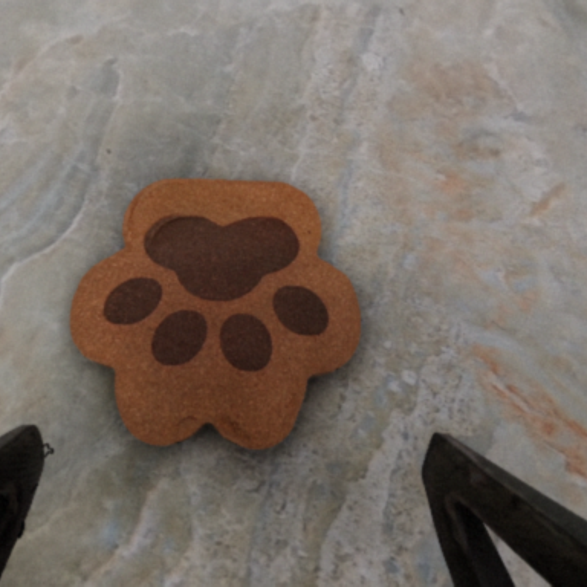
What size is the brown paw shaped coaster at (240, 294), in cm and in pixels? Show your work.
Real span ≈ 11.9 cm
Opposite edges: (71, 308), (360, 318)
Apparent span = sqrt((360 - 71)^2 + (318 - 308)^2) = 289 px
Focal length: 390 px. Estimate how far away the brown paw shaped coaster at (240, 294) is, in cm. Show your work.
Depth = focal length * real span / apparent span = 390 * 11.9 / 289 = 16.1 cm
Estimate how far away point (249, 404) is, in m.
0.144
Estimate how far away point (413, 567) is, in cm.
12.9
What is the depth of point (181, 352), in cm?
15.2
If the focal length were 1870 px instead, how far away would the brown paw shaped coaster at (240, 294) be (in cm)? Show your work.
Depth = focal length * real span / apparent span = 1870 * 11.9 / 289 = 77.0 cm
